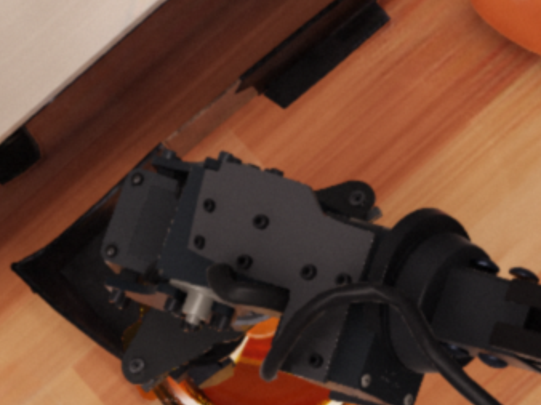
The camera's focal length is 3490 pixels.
Which has the lower depth value, point [375, 162] or point [152, 272]?
Point [152, 272].
What distance is point [399, 196] from the camera at?
Around 1.27 m.
Could you check which is nearer to the camera, point [413, 376] or point [162, 92]?
Point [413, 376].
How far does the camera sit from point [191, 365]?
Around 1.15 m.
Estimate depth: point [501, 191].
Around 1.27 m.
Calculate the distance from point [191, 365] to point [413, 376].
Around 0.17 m.
